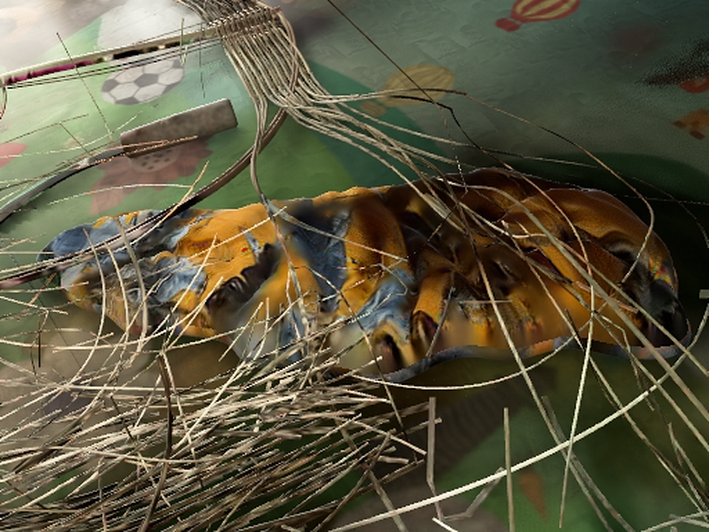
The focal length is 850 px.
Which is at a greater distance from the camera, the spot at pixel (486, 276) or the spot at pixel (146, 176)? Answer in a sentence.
Comparing how far the spot at pixel (486, 276) and the spot at pixel (146, 176) are from the camera, the farther is the spot at pixel (146, 176).

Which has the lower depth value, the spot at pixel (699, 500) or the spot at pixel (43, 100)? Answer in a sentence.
Out of the spot at pixel (699, 500) and the spot at pixel (43, 100), closest to the camera is the spot at pixel (699, 500).

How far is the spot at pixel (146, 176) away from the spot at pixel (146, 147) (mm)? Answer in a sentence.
Between the spot at pixel (146, 176) and the spot at pixel (146, 147), the distance is 26 mm.

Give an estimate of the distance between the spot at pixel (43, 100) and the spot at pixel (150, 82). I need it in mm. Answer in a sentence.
The spot at pixel (150, 82) lies at a distance from the spot at pixel (43, 100) of about 104 mm.

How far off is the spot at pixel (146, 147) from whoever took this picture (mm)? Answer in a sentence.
The spot at pixel (146, 147) sits 687 mm from the camera.

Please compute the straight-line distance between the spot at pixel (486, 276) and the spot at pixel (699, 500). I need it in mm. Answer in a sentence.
A straight line from the spot at pixel (486, 276) to the spot at pixel (699, 500) would be 168 mm long.

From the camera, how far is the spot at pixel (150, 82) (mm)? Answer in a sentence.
The estimated depth of the spot at pixel (150, 82) from the camera is 787 mm.

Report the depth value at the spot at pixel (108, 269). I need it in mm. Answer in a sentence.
The depth of the spot at pixel (108, 269) is 582 mm.

